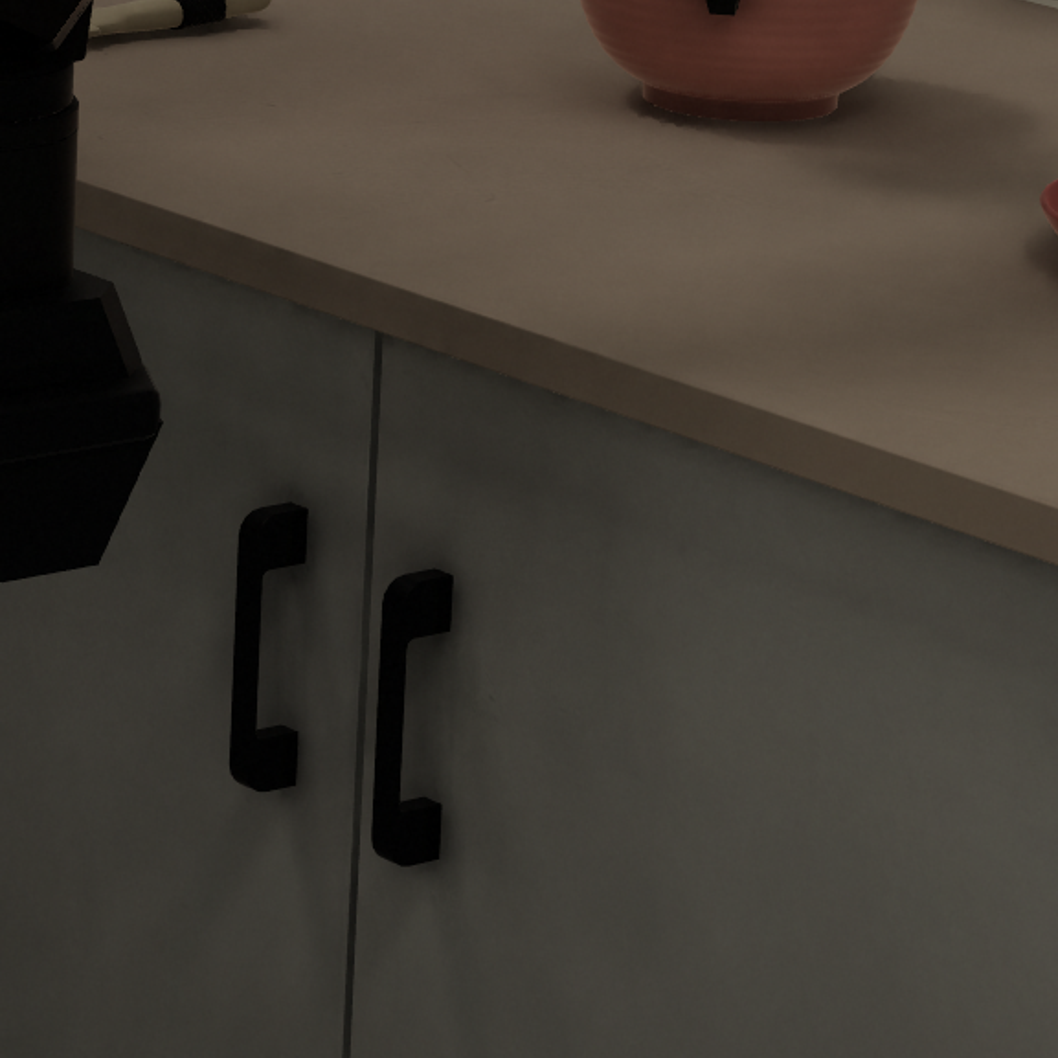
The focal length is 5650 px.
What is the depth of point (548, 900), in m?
1.958
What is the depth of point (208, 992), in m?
2.109
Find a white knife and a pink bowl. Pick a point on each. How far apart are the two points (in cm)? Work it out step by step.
White knife: at (147, 11), depth ≈ 234.6 cm
Pink bowl: at (812, 17), depth ≈ 222.1 cm
Gap in the image plane ≈ 27.9 cm
Depth gap = 234.6 - 222.1 = 12.5 cm
Straight-line distance = √(gap in the image plane² + depth gap²) = √(27.9² + 12.5²) = 30.6 cm
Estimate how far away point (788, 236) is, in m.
2.068
